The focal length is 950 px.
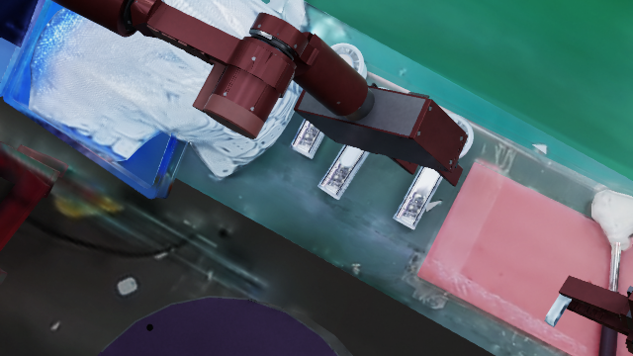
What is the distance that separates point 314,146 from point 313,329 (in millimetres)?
518

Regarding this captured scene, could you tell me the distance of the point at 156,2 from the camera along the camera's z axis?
845 millimetres

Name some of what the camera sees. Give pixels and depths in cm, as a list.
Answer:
- blue tray (148, 169): 127.0 cm

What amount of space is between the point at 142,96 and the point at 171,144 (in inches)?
2.88

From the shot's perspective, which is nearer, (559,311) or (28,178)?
(559,311)

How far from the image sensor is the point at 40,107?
125.2 centimetres

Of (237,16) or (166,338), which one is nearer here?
(237,16)

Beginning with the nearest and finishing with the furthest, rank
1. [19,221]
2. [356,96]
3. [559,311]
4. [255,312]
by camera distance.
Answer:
1. [356,96]
2. [559,311]
3. [255,312]
4. [19,221]

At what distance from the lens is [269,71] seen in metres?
0.815

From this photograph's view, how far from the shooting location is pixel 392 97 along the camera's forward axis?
0.927m

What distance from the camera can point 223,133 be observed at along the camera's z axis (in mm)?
1202

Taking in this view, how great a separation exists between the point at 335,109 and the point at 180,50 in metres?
0.351

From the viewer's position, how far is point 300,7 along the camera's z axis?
4.164 feet

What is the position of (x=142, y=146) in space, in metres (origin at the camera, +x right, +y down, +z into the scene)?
(-0.234, -0.042, 1.277)

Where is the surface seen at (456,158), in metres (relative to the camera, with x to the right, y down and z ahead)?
(0.141, -0.019, 0.952)

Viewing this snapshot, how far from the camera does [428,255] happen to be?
120.3 centimetres

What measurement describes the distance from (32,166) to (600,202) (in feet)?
3.809

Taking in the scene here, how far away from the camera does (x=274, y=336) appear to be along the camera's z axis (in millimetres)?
1644
